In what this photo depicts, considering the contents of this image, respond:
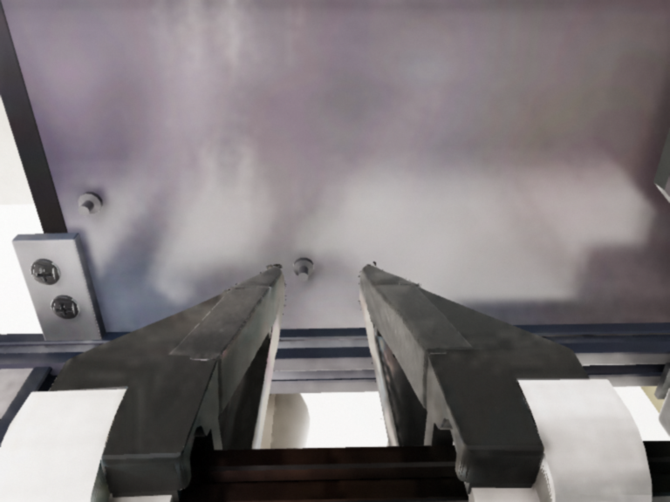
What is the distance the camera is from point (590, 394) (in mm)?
84

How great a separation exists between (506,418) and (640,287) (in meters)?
0.19

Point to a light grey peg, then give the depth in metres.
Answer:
(94, 202), 0.205 metres

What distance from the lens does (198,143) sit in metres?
0.20

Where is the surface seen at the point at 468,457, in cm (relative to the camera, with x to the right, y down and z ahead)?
(1.8, 2.8, 7.5)

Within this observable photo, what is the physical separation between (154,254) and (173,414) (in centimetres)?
14.9

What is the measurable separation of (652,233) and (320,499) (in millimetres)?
198

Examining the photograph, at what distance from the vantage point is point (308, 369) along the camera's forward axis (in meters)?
0.23

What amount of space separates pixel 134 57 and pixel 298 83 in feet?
0.18

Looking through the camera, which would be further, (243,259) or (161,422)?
(243,259)

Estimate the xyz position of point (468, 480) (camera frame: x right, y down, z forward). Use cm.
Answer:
(1.9, 3.2, 7.7)

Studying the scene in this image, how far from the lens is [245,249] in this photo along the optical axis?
0.22m

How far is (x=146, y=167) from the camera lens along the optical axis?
203 mm

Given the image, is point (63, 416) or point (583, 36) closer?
point (63, 416)

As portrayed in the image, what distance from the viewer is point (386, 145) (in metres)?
0.20

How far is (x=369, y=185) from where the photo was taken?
209 mm

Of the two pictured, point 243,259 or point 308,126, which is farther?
point 243,259

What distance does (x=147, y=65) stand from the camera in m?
0.18
